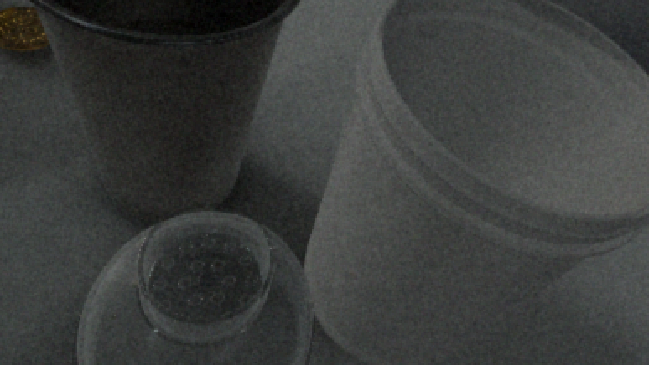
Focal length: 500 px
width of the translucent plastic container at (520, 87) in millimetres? 92
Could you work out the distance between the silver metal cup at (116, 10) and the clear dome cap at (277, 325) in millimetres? 143
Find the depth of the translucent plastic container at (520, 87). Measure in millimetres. 204
